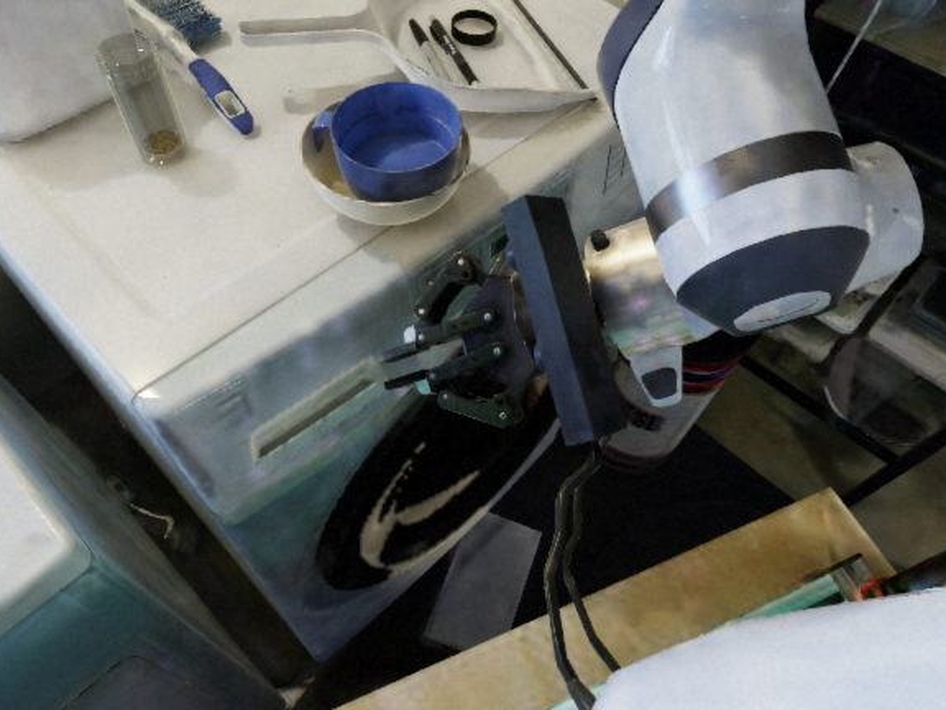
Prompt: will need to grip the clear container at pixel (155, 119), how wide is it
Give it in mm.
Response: It measures about 45 millimeters.

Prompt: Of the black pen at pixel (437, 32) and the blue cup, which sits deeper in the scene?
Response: Farther: the black pen

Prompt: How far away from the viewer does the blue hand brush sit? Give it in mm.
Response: Maybe 640 millimeters.

